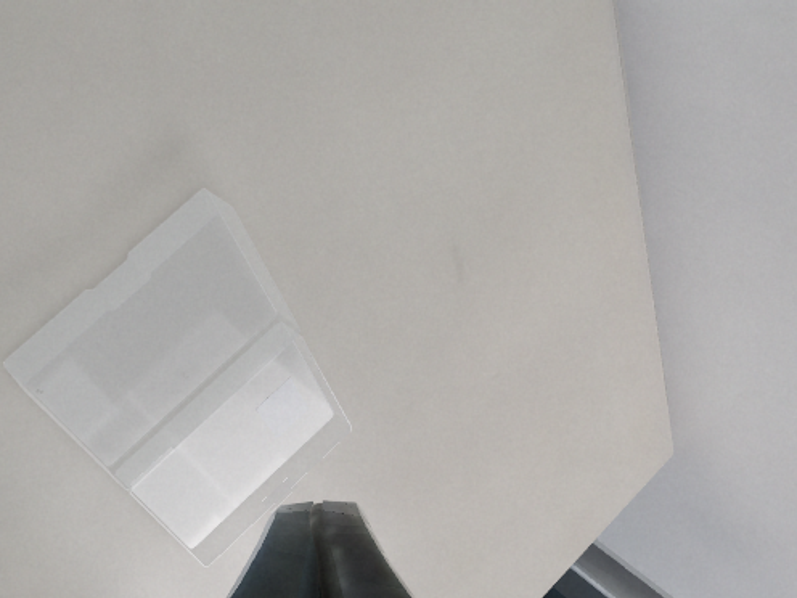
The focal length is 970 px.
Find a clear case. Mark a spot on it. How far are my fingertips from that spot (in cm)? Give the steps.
Where the fingertips would meet: at (317, 570), depth ≈ 12.5 cm
Clear case: at (171, 372), depth ≈ 43.6 cm
Forward = object depth - fingertip depth = 43.6 - 12.5 = 31.1 cm
Right of the fingertips ≈ -5.5 cm
Down from the fingertips ≈ -3.0 cm
Total distance = sqrt(forward^2 + right^2 + down^2) = sqrt(31.1^2 + (-5.5)^2 + (-3.0)^2) = 31.7 cm
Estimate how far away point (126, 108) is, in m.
0.353
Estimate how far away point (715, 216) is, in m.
0.574
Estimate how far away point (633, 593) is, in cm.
134.0
